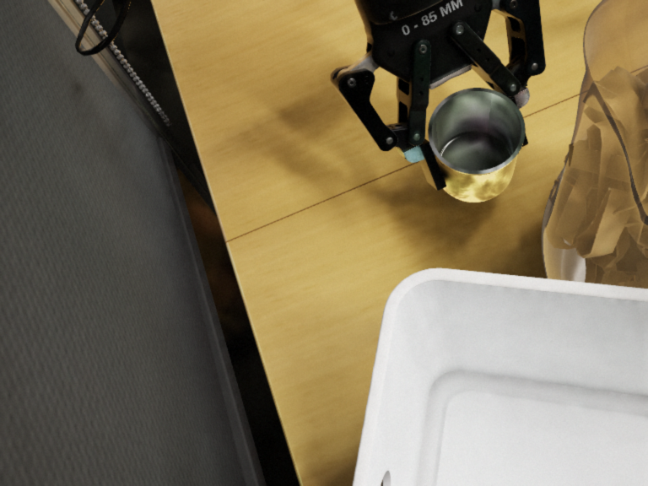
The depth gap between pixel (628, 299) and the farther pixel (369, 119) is 13 centimeters.
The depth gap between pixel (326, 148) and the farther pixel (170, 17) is 10 centimeters.
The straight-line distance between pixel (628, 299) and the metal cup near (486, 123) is 21 centimeters.
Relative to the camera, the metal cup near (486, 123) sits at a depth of 49 centimeters.
